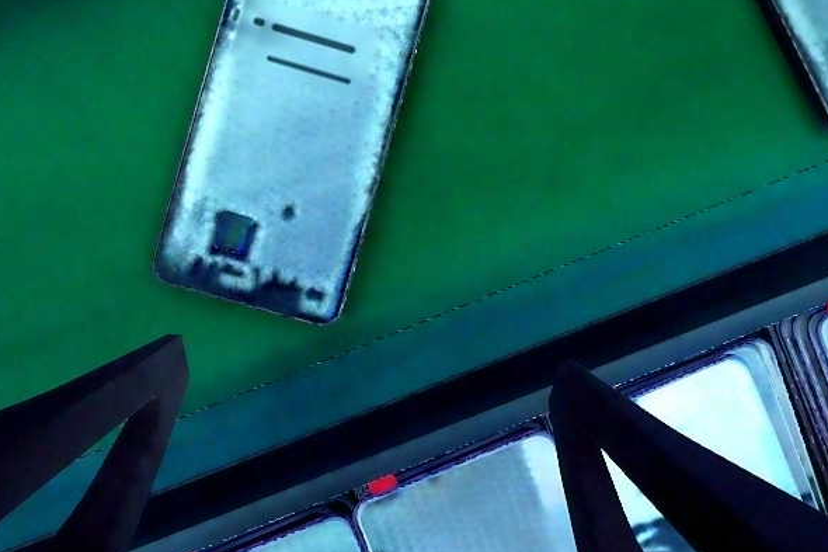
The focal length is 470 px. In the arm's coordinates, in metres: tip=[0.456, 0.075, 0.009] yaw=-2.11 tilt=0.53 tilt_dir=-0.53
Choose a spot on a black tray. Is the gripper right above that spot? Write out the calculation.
Black tray: at (811, 261)
Spot straight below the gripper: (376, 323)
Error right in the image: about 0.162 m
Error up in the image: about 0.037 m
Image right, in the arm's axes = (cos(yaw), sin(yaw)) = (cos(-2.11), sin(-2.11)) = (-0.513, -0.858)
Image up, in the arm's axes = (-sin(yaw), cos(yaw)) = (0.858, -0.513)
Move = error right * image right + error up * image up = 0.162 * (-0.513, -0.858) + 0.037 * (0.858, -0.513) = (-0.051, -0.158) m
New position = tip + move = (0.456, 0.075) + (-0.051, -0.158) = (0.405, -0.083) m
Distance to move = sqrt((-0.051)^2 + (-0.158)^2) = 0.166 m
Lined up (within 0.02 m)? 0.166 >= 0.02, so no
